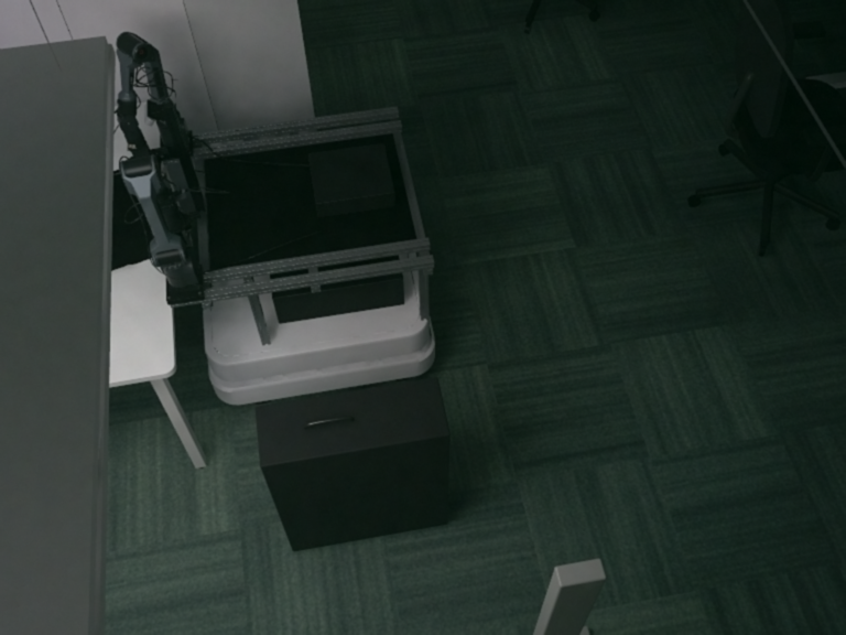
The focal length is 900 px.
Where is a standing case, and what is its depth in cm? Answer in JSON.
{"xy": [383, 487], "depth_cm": 280.9}
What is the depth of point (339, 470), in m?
2.649
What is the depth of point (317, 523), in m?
2.944
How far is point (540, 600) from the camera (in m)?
3.013
